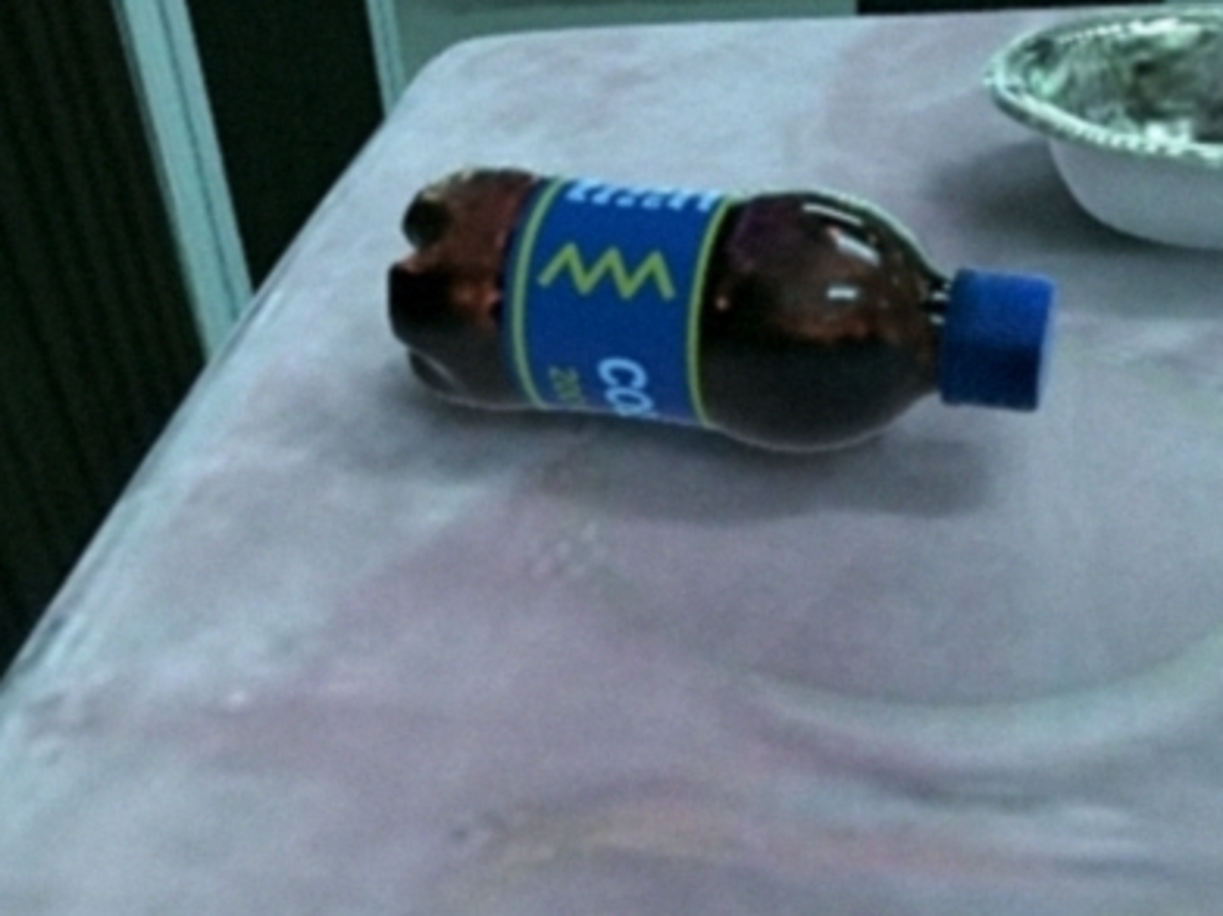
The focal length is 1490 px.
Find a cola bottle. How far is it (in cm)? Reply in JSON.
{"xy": [811, 304], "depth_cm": 30.3}
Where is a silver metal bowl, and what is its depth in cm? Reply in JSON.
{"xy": [1152, 117], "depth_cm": 46.9}
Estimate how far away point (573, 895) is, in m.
0.235
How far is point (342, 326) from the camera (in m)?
0.410
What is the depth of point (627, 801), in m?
0.252
